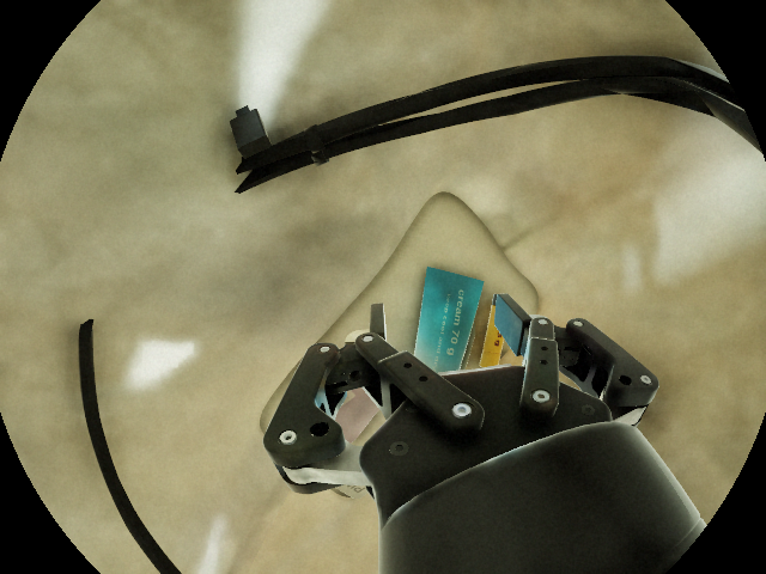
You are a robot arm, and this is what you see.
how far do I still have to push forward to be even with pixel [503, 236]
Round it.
2 inches
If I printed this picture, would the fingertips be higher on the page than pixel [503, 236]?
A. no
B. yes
A.
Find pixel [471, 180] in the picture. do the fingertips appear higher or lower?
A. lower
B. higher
A.
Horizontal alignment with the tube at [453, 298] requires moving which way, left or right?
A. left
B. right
B.
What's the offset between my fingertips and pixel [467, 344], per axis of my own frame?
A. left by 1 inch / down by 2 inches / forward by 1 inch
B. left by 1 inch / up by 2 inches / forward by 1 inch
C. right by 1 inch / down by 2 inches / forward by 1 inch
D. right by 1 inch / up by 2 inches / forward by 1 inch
C.
